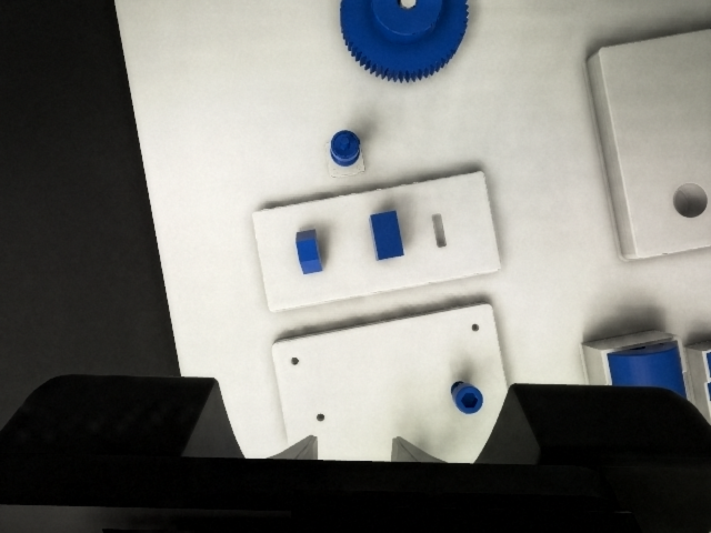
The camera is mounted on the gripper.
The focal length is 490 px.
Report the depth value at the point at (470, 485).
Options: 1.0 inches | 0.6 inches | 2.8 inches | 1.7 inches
1.7 inches
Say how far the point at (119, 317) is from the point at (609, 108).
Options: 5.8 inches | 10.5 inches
10.5 inches
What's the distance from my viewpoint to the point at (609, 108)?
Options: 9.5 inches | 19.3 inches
9.5 inches
